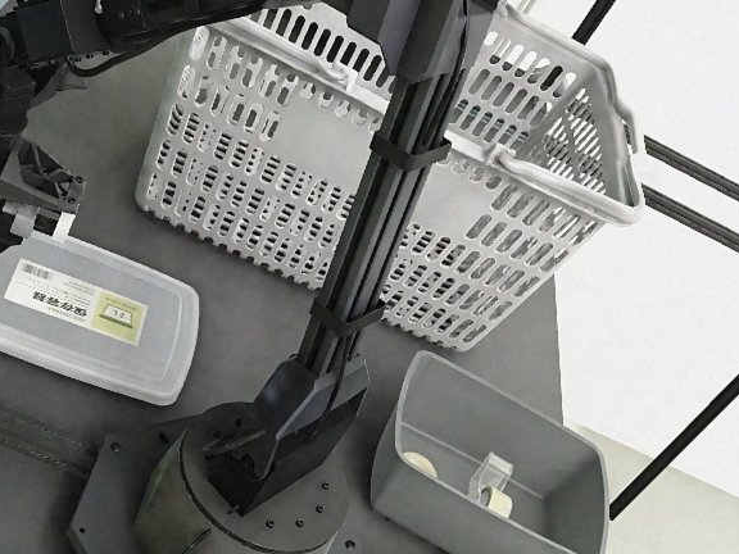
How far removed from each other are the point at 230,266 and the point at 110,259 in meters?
0.129

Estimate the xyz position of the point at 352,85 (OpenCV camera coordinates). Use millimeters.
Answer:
(-14, -157, 919)

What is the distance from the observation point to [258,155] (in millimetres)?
1238

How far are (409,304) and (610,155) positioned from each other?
0.843ft

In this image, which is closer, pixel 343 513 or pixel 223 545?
pixel 223 545

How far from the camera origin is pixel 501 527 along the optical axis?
2.975 feet

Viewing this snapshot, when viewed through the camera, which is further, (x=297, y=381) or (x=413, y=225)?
(x=413, y=225)

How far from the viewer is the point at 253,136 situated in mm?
985

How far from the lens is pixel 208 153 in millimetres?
1005

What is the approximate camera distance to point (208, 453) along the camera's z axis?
700 mm

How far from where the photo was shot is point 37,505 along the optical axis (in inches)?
31.34

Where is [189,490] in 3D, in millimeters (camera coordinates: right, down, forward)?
(-116, 138, 726)

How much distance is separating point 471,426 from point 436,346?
5.45 inches

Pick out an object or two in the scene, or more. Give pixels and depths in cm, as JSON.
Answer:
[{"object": "grey shopping basket", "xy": [445, 216], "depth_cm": 101.7}]

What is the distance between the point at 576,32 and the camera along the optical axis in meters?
1.687

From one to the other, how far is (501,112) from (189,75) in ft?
1.149

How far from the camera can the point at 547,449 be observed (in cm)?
103.4

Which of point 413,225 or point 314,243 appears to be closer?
point 314,243
